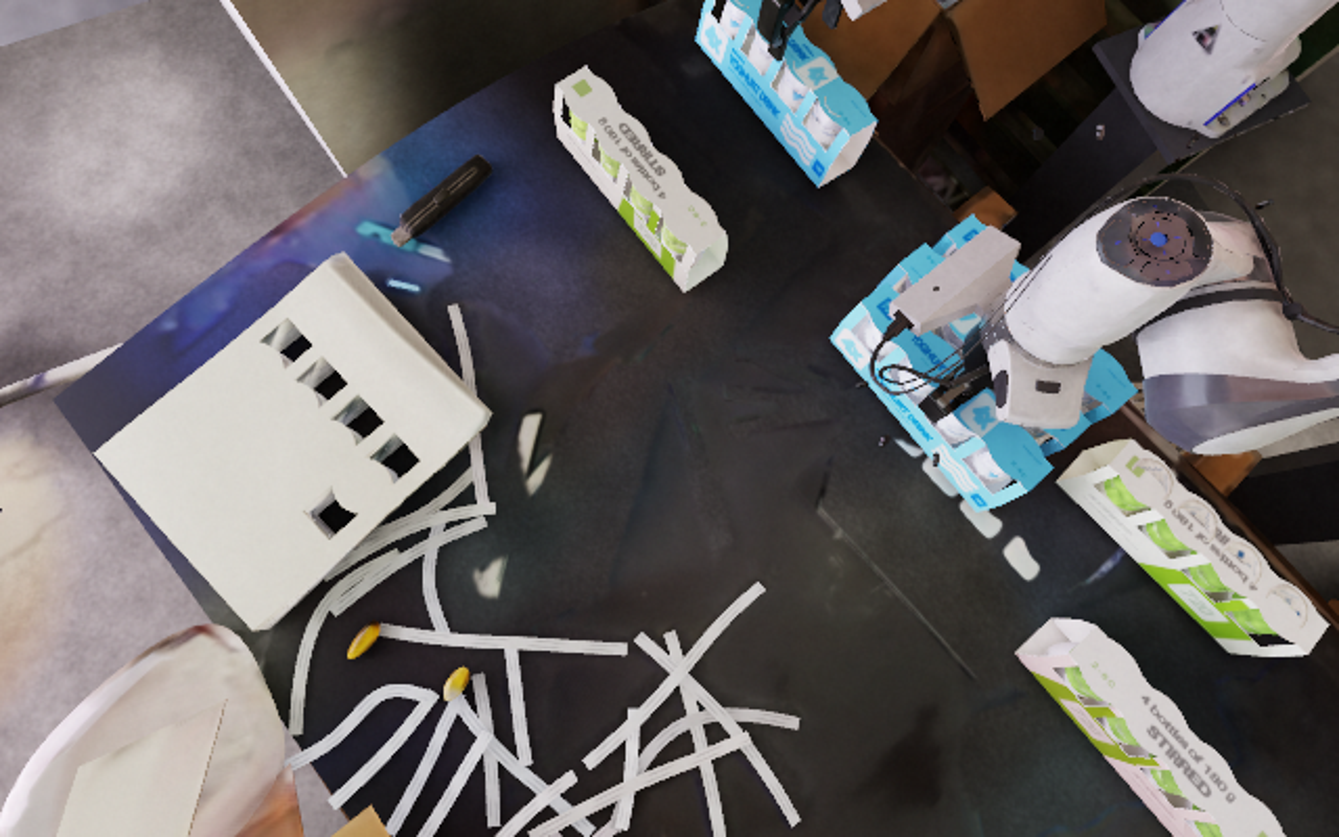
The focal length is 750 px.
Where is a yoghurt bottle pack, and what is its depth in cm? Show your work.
Position in the image: (595, 132)
Endpoints: (560, 81), (714, 271)
Size in the image = √((714 - 560)² + (271 - 81)²) = 245 px
Physical size ≈ 28.8 cm
Depth = focal length · physical size / size in the image = 750 · 28.8 / 245 = 88.2 cm
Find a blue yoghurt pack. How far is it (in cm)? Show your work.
Position in the image: (800, 82)
Endpoints: (751, 107), (819, 50)
Size in the image = √((819 - 751)² + (107 - 50)²) = 89 px
Physical size ≈ 11.4 cm
Depth = focal length · physical size / size in the image = 750 · 11.4 / 89 = 96.1 cm
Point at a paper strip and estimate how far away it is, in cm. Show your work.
Position in the image: (465, 528)
Endpoints: (328, 608), (482, 517)
Size in the image = √((482 - 328)² + (608 - 517)²) = 179 px
Physical size ≈ 19.0 cm
Depth = focal length · physical size / size in the image = 750 · 19.0 / 179 = 79.6 cm
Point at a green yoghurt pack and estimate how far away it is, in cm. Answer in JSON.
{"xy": [1191, 785], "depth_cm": 73.4}
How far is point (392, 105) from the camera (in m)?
1.351
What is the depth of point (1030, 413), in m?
0.628
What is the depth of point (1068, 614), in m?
0.865
